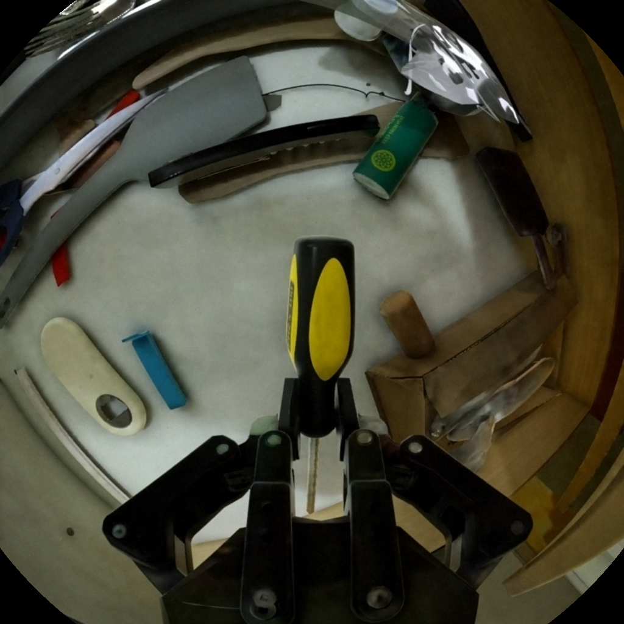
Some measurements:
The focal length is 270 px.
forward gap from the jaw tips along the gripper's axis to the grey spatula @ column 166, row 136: 3.2 centimetres
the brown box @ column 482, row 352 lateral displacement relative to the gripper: 11.2 centimetres right
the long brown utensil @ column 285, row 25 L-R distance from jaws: 1.9 centimetres left
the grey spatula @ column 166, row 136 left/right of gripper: Left
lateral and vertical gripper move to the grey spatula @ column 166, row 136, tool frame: 8.4 centimetres left and 13.8 centimetres up
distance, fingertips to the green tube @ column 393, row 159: 13.5 centimetres
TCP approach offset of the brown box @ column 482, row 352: 2.3 centimetres
